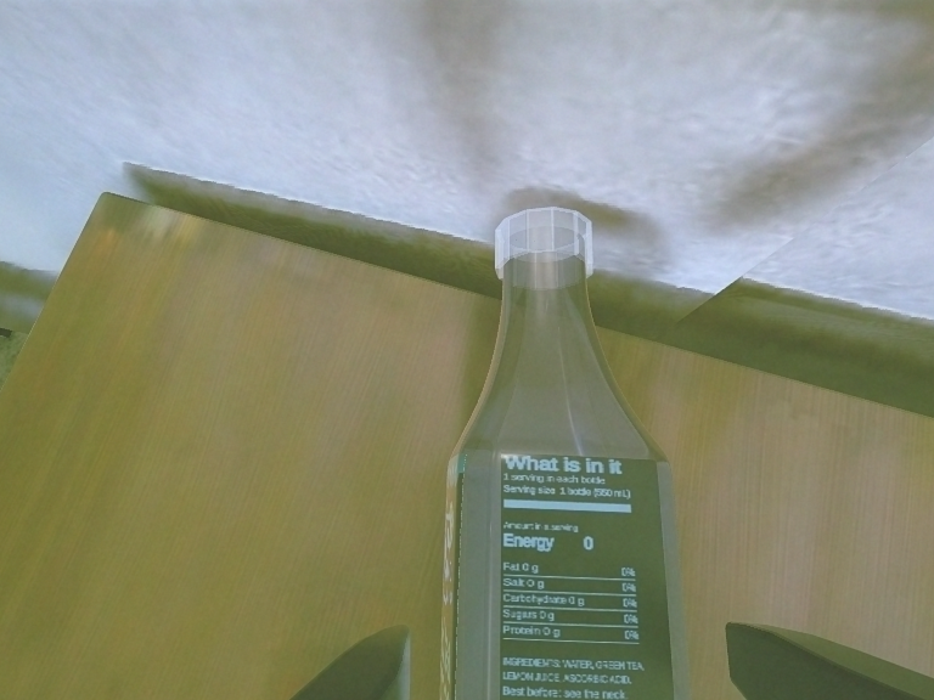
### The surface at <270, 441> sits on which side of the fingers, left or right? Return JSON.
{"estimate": "left"}

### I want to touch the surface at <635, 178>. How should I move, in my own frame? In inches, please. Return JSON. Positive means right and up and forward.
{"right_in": 1.3, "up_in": 5.4, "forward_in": 1.2}

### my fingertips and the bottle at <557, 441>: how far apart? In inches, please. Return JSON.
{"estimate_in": 2.1}

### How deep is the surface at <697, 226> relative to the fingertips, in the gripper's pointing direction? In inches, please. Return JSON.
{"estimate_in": 1.9}

